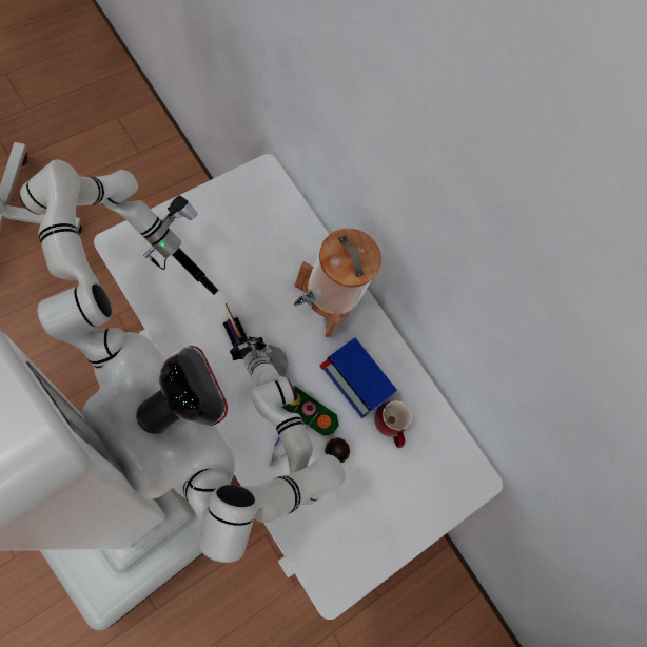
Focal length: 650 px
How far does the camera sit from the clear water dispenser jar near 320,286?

5.4 feet.

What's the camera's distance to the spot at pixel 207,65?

7.1 feet.

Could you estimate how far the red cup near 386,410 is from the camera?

5.9 feet.

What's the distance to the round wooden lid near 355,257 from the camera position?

5.1 feet.

